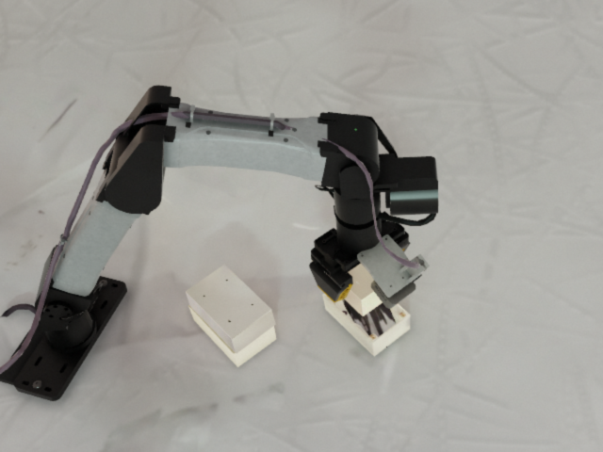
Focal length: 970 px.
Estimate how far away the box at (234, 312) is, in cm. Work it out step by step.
Physical span ≈ 11.5 cm
Edge pixels: (202, 279), (258, 336)
Span in pixels = sqrt((258 - 202)^2 + (336 - 279)^2) = 80 px
Depth = focal length * physical span / span in pixels = 970 * 11.5 / 80 = 139.4 cm
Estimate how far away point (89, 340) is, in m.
1.35
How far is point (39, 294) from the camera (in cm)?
124.6
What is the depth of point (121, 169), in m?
1.06
